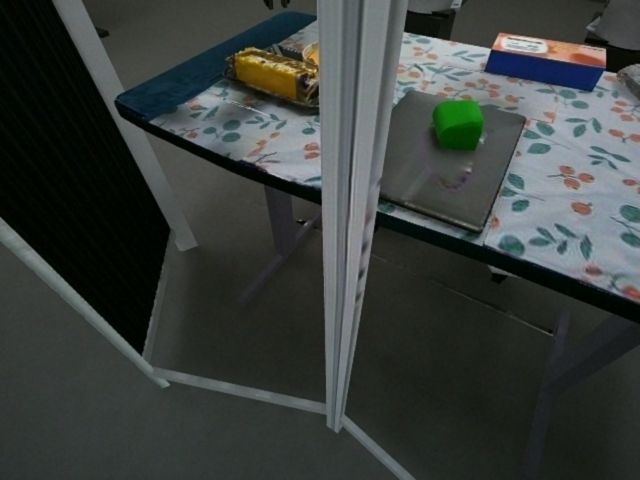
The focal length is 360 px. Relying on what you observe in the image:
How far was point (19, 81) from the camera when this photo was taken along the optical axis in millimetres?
634

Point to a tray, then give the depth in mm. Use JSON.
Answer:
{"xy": [313, 105], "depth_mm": 637}

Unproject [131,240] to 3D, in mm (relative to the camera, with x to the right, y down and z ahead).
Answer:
(-525, 1, 989)

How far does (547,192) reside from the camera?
1.662ft

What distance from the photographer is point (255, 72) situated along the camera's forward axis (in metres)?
0.689

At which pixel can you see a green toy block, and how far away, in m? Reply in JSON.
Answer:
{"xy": [460, 121], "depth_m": 0.523}

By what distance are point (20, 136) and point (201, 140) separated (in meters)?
0.322

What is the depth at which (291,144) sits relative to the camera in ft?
1.952

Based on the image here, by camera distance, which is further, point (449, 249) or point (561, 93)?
point (561, 93)

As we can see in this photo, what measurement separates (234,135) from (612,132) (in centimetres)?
64.1

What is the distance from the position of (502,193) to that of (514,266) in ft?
0.397

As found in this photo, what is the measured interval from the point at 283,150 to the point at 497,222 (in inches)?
13.38

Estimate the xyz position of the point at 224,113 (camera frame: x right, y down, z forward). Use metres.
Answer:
(-0.178, -0.236, 0.663)

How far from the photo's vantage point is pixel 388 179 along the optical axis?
1.682 feet

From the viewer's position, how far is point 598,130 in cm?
60.3

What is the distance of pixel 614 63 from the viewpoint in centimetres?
83.1

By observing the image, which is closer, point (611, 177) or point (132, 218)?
point (611, 177)

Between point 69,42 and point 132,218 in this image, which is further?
point 132,218

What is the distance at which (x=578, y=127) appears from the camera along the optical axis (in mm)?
610
